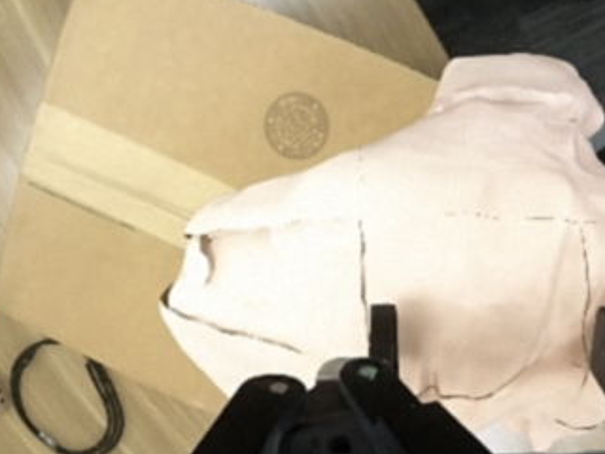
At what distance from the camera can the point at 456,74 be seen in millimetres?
312

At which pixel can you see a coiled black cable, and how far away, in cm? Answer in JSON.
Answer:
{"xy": [14, 390], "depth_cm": 86.6}

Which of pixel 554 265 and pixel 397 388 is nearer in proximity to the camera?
pixel 397 388

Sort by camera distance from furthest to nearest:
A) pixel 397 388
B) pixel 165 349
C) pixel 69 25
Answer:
pixel 165 349
pixel 69 25
pixel 397 388

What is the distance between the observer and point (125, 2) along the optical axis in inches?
17.61

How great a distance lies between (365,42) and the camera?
0.678 metres

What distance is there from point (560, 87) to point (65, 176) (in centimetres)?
41.0

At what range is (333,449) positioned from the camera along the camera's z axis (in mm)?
116

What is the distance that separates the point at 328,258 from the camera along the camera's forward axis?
7.20 inches

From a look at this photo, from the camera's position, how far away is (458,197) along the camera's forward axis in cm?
17.6

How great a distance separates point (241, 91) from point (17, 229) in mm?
250

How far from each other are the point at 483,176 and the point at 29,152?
439mm

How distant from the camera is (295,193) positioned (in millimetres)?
189

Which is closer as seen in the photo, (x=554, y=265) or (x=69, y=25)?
(x=554, y=265)

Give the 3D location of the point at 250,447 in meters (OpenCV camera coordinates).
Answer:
(-0.010, 0.038, 0.097)

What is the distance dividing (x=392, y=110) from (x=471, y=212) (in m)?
0.284

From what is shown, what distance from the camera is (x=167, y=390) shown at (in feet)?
1.732

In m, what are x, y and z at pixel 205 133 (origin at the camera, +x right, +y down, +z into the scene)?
(-0.080, -0.076, 0.466)
